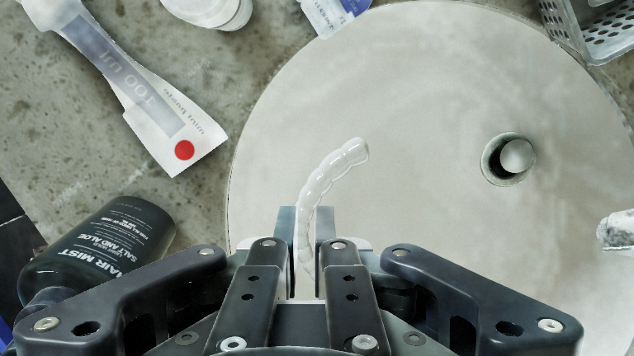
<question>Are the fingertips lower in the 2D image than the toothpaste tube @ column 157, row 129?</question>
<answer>Yes.</answer>
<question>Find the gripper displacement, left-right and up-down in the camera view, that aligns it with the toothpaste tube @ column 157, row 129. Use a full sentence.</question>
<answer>Move the gripper 0.109 m to the left and 0.013 m up.</answer>
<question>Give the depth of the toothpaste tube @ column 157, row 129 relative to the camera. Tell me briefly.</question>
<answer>Looks like 0.343 m.</answer>
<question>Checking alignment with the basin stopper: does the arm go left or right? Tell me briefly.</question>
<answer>I'm going with right.</answer>
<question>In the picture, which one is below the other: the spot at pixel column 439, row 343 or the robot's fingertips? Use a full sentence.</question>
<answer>In the picture, the spot at pixel column 439, row 343 is below the robot's fingertips.</answer>
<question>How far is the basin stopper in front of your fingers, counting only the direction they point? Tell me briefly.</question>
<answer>0.320 m ahead.</answer>
